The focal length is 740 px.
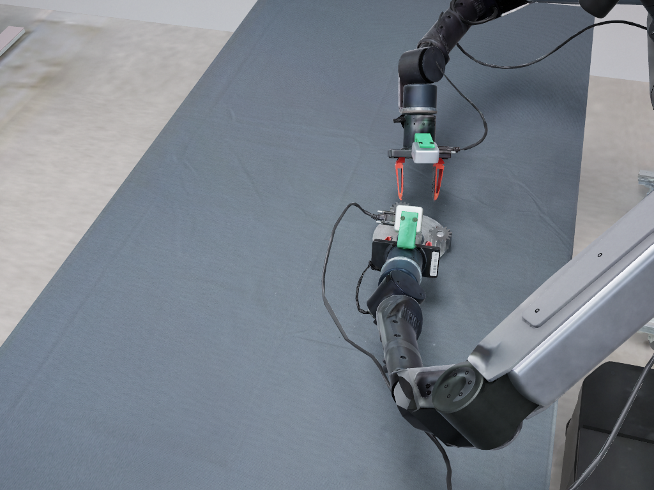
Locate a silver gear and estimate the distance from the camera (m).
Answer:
[432,237], 1.313 m

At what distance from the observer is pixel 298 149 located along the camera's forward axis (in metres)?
1.556

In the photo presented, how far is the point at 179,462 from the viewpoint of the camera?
105.7cm

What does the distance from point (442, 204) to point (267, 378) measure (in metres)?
0.502

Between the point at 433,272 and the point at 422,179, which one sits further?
the point at 422,179

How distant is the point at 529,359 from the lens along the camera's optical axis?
2.420 ft

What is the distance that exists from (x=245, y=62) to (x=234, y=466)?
3.538ft

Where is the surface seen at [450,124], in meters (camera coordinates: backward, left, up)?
(-1.597, -0.268, 0.263)

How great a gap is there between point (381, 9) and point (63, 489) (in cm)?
144.6

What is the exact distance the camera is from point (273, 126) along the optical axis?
5.307 feet

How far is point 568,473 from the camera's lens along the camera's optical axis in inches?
68.62

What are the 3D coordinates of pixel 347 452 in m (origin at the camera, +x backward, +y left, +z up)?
(-1.058, -0.029, -0.298)

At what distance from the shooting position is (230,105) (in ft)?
5.516

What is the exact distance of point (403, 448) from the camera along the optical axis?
3.469 ft

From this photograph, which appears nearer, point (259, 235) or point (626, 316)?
point (626, 316)

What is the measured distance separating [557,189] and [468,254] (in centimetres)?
25.8

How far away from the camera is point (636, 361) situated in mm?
2212

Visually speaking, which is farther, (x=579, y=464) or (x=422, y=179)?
(x=579, y=464)
